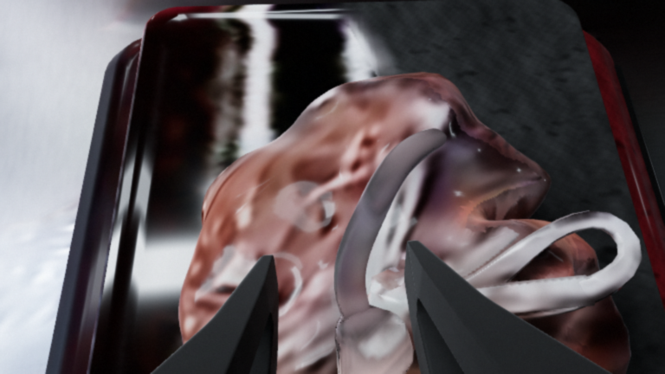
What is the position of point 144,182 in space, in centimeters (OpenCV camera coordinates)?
(-9.2, -0.2, 21.2)

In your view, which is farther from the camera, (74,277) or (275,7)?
(275,7)

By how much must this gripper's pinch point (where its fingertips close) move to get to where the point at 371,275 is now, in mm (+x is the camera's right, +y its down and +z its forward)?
(10, 7, 22)

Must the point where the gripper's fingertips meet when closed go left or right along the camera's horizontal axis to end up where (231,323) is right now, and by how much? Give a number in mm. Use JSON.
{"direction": "left", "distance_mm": 20}

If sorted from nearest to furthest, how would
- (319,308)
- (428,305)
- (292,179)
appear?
(428,305)
(319,308)
(292,179)

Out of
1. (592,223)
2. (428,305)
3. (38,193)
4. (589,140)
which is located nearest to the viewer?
(428,305)

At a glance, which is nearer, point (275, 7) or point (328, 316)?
point (328, 316)

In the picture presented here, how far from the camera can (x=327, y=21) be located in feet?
0.811

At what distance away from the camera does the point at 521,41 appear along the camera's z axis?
0.799ft

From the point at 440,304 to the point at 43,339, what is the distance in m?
0.286

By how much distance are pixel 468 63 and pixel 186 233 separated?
0.173 m

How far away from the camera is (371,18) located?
247 mm

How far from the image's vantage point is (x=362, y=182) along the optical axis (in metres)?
0.150

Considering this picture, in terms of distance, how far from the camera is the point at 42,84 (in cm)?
34.1

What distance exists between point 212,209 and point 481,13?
0.621ft

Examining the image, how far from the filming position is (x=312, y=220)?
0.499 feet

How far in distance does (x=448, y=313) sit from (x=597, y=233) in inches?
6.39

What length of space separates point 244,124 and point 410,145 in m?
0.122

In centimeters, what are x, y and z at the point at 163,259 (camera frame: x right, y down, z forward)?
(-7.8, 3.3, 20.0)

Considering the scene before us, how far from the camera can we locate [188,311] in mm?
146

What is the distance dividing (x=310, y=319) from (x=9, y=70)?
0.355 meters

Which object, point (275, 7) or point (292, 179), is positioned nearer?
point (292, 179)

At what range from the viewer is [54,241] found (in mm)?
294

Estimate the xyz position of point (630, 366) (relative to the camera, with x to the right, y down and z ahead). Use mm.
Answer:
(126, 76, 182)

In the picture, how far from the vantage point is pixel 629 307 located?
190mm

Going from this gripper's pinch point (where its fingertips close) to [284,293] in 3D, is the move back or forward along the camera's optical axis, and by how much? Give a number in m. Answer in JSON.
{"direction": "forward", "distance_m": 0.026}

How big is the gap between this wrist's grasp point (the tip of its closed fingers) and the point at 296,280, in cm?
3.2
